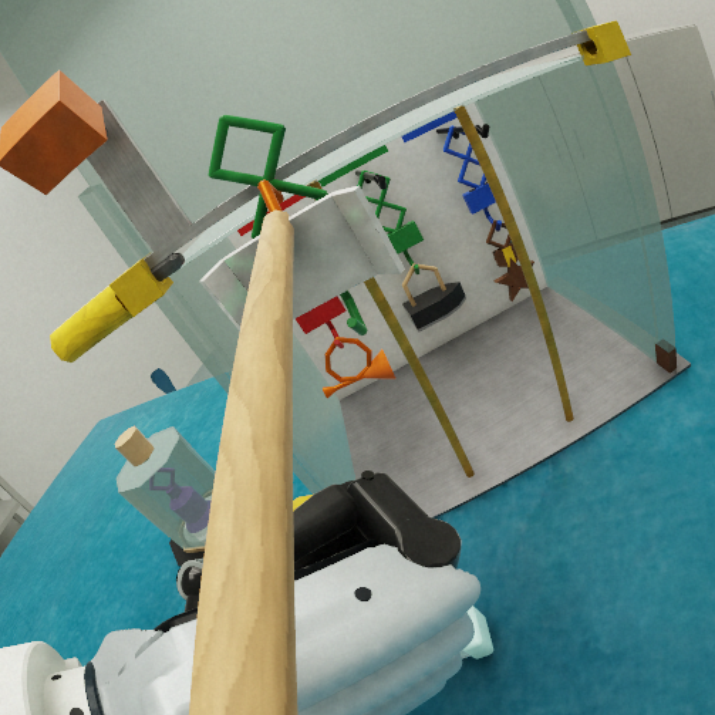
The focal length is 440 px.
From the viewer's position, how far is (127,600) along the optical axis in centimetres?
34.8

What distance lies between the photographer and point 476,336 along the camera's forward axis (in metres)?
0.425

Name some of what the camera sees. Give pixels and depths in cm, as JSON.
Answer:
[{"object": "cover", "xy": [165, 465], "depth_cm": 31.1}, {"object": "pole", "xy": [246, 609], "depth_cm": 3.2}, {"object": "iron", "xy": [415, 307], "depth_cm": 37.4}, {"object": "yellow cylinder", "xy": [76, 331], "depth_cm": 18.9}, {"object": "brown star pendant", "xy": [502, 256], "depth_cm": 36.8}, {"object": "horn", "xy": [375, 367], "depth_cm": 33.1}]

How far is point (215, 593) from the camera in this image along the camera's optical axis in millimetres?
33

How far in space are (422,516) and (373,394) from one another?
0.309m

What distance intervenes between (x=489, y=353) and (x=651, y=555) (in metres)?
0.238

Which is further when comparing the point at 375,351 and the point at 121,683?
the point at 375,351

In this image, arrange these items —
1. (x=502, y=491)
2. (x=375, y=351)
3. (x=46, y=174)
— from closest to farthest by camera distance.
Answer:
1. (x=46, y=174)
2. (x=502, y=491)
3. (x=375, y=351)

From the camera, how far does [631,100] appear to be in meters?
1.351

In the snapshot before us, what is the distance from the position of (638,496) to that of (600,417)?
70 millimetres

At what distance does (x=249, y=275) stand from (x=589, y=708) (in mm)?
235

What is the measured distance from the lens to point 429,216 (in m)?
0.382

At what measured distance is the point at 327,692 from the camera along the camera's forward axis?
0.262ft

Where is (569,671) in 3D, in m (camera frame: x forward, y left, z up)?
(0.159, -0.108, -0.150)

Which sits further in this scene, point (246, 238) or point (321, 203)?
point (246, 238)

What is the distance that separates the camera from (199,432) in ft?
1.859

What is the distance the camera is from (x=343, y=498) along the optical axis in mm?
135

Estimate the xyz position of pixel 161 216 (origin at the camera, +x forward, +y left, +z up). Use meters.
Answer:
(0.178, 0.087, 0.065)
